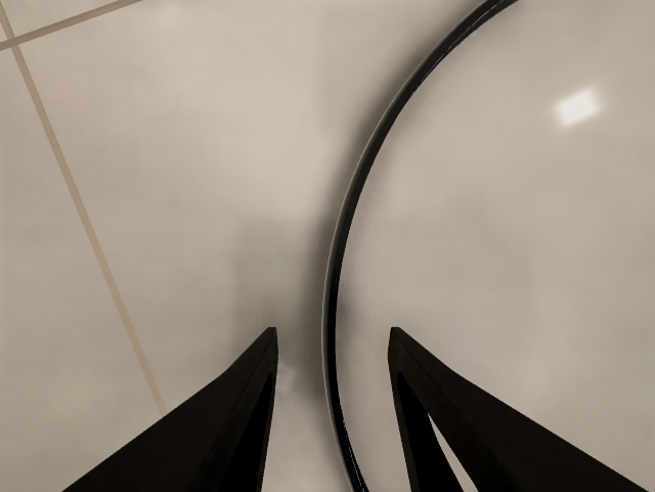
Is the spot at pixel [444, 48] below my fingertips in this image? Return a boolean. false
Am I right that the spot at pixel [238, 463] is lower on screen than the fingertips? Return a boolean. true
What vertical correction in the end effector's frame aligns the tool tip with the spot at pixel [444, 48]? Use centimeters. up by 9 centimeters
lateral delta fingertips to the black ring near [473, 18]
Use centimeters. right by 5 centimeters
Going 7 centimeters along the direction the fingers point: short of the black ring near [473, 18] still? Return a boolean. false
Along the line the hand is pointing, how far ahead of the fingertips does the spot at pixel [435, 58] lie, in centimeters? 5 centimeters
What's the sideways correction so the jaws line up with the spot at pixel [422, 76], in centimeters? right by 3 centimeters
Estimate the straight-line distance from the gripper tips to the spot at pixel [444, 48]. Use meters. 0.12 meters
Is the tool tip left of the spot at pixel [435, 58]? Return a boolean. true
